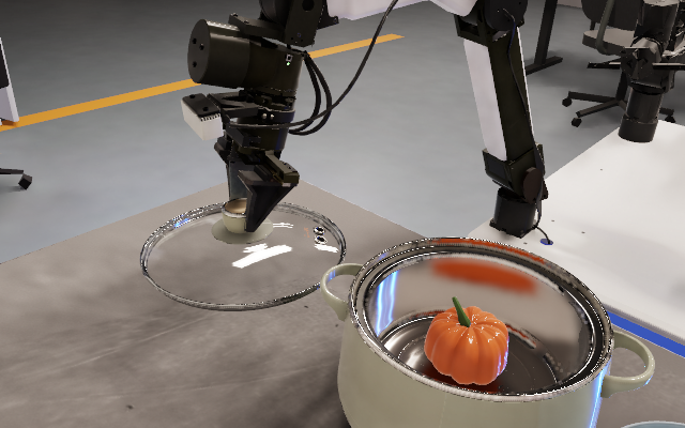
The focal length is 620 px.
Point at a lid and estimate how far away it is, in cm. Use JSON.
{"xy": [218, 265], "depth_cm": 66.2}
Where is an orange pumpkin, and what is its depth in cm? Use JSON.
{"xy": [468, 346], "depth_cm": 56.8}
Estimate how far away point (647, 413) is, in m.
0.642
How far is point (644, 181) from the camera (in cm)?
110.6
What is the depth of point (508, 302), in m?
0.668
